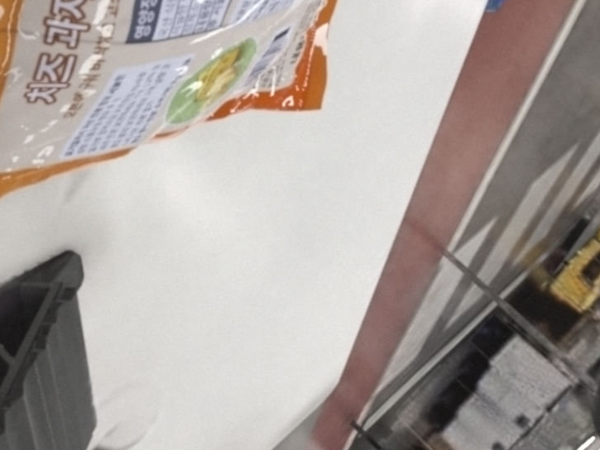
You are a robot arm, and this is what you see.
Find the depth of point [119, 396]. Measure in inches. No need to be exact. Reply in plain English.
Depth: 28 in.

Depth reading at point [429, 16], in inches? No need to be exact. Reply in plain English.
It's 25 in away.

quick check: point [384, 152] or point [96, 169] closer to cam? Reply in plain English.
It's point [96, 169].

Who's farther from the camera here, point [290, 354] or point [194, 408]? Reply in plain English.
I'd go with point [290, 354].

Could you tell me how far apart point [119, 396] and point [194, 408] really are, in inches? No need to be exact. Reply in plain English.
Just about 7 in.

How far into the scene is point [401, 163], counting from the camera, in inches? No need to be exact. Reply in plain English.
Point [401, 163] sits about 33 in away.

